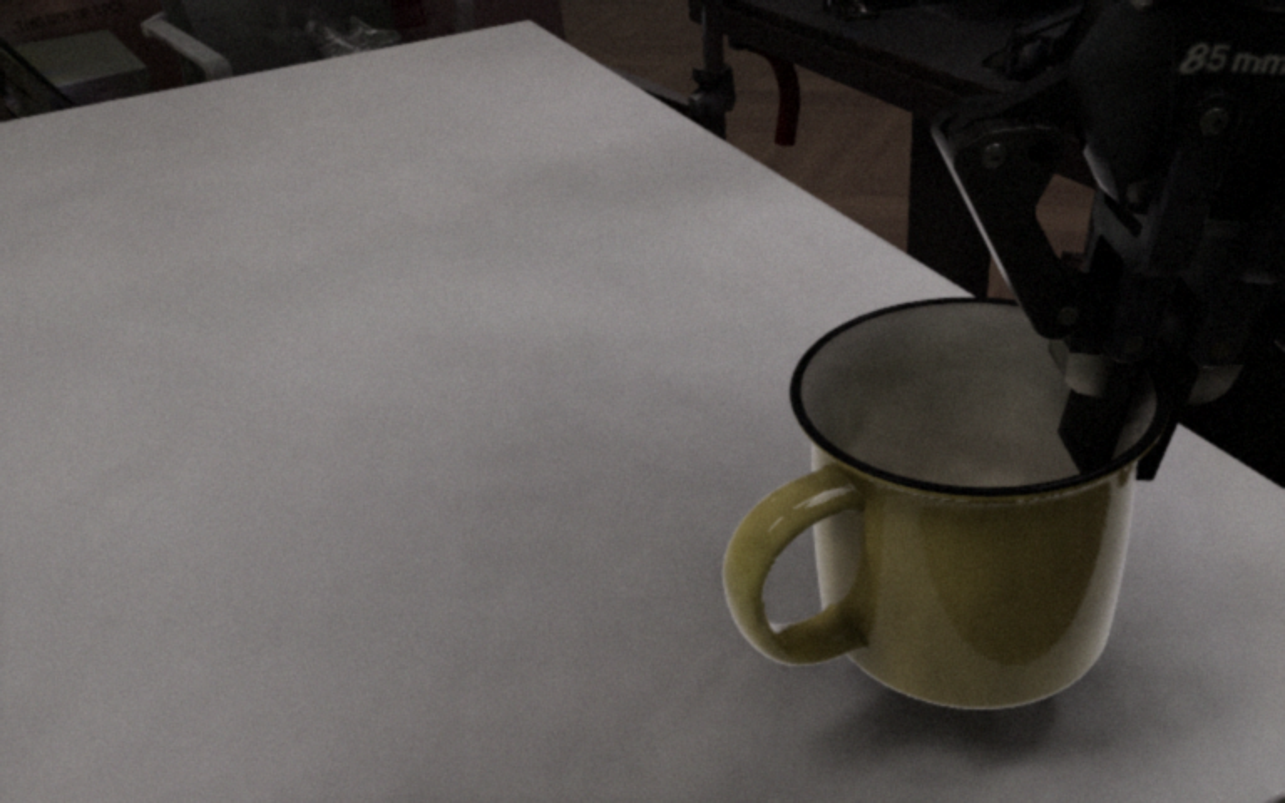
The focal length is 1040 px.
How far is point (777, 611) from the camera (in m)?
0.368
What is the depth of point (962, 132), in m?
0.235
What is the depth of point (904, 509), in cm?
25.9
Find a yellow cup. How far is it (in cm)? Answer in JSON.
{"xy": [974, 405], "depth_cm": 32.8}
